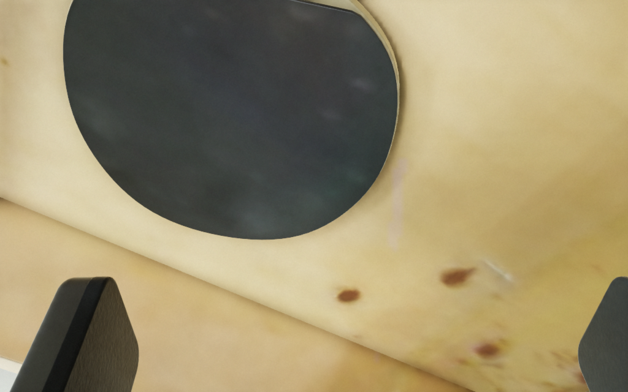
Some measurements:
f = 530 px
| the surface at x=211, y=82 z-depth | 0.23 m |
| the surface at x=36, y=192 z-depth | 0.31 m |
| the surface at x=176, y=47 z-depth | 0.22 m |
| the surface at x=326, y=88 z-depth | 0.23 m |
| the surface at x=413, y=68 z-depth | 0.24 m |
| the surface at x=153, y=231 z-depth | 0.33 m |
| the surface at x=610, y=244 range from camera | 0.30 m |
